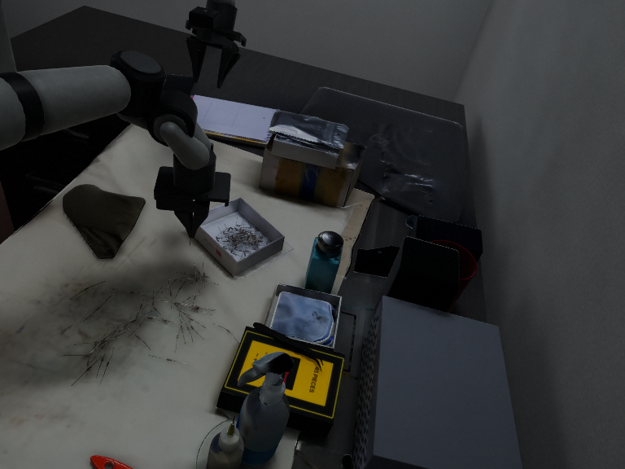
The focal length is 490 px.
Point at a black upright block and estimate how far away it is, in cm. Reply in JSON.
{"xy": [431, 264], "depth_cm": 67.5}
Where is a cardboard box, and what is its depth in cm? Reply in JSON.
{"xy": [273, 181], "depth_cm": 97.0}
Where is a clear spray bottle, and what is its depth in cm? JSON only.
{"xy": [271, 416], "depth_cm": 52.5}
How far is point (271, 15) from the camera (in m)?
2.13
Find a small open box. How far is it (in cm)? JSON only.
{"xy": [328, 299], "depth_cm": 76.8}
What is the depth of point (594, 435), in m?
0.52
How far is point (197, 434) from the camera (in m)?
0.60
